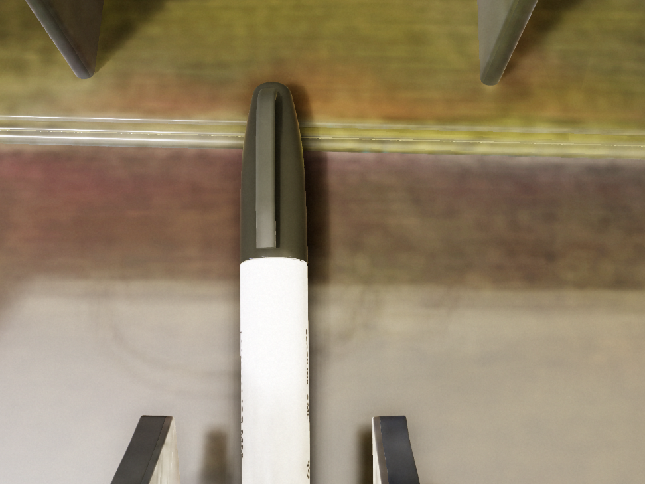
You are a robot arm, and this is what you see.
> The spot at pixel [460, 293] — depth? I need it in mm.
The depth is 201 millimetres.
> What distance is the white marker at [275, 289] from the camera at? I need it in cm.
Around 18.2 centimetres.
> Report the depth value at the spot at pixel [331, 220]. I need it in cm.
Approximately 20.7 centimetres.
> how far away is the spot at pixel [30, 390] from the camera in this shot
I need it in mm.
About 194 millimetres from the camera.
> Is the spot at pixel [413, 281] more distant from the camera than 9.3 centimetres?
Yes.
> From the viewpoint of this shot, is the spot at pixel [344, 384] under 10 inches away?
Yes.
